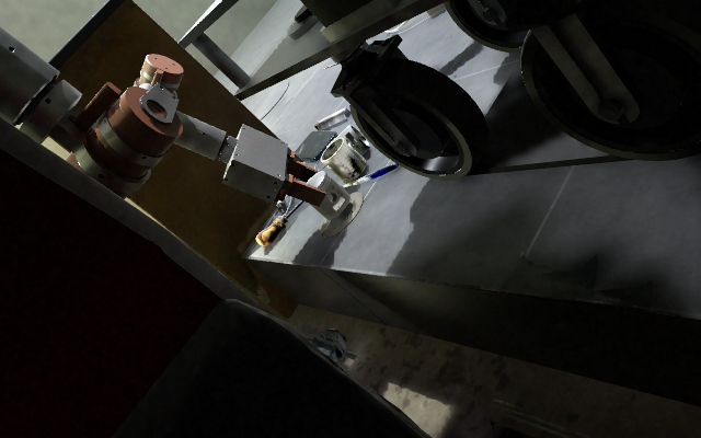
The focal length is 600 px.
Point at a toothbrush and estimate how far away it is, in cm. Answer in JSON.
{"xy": [362, 180], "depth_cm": 103.1}
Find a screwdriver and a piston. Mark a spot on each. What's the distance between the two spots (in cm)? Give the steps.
Screwdriver: pixel (266, 241), depth ≈ 114.6 cm
Piston: pixel (344, 160), depth ≈ 104.4 cm
Difference in the image plane ≈ 20.7 cm
Depth difference = 114.6 - 104.4 = 10.2 cm
Distance = √(difference in the image plane² + depth difference²) = √(20.7² + 10.2²) = 23.1 cm
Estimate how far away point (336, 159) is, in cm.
104.0
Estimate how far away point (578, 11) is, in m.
0.46
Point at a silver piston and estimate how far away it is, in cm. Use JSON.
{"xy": [321, 182], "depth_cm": 96.5}
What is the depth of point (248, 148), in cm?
93.6
